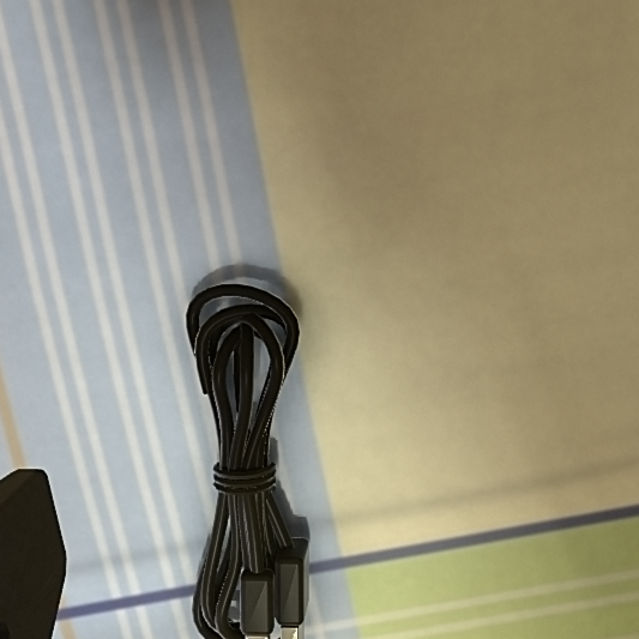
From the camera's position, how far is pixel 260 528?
0.269m

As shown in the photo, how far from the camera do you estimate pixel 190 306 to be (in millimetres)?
260

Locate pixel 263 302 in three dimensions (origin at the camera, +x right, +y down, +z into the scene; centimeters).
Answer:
(-1.3, -0.4, 25.4)

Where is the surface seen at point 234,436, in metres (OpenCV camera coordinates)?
(-0.020, 0.027, 0.262)

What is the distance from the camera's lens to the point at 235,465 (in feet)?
0.868

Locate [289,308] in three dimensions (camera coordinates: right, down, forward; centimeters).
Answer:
(-0.7, -0.3, 25.5)

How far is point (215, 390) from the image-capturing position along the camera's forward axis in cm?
25.7

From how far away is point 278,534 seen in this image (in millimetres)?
271

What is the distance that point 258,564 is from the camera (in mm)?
268

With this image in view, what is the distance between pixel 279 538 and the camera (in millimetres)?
272

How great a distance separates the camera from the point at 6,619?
10.8 cm

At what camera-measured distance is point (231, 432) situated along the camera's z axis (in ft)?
0.866

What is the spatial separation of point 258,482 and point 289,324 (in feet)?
0.127
